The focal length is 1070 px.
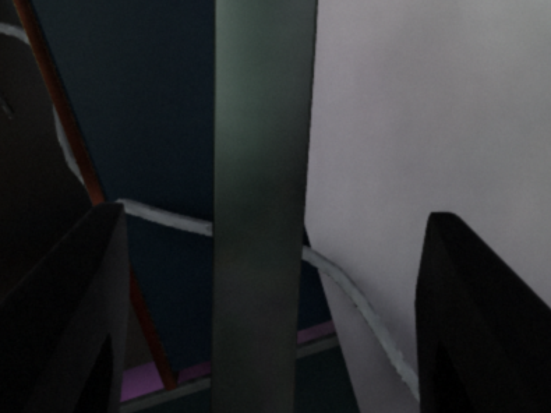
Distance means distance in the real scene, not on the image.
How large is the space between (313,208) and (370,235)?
0.048 ft

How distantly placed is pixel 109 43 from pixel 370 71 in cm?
5.7

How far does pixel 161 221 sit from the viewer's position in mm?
240

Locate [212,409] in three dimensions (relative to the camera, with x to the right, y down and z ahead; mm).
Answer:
(-7, 24, 127)

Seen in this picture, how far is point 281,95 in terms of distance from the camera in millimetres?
115

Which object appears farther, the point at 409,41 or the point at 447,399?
the point at 409,41

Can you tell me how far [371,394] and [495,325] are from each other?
169mm

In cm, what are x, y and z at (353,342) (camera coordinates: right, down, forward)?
(1.8, 3.2, 25.2)

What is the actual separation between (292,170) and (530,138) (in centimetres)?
13.2

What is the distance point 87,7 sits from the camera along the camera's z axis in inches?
9.06

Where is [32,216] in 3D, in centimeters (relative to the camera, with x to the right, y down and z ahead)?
(-22.5, 1.0, 98.8)

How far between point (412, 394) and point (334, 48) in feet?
0.280

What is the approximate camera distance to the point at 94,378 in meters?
0.111

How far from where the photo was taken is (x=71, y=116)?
237 millimetres

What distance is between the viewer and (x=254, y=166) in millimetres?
118

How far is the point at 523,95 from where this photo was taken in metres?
0.235

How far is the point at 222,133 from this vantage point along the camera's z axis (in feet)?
0.382

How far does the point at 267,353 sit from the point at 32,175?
88.1 cm

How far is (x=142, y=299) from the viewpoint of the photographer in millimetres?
251
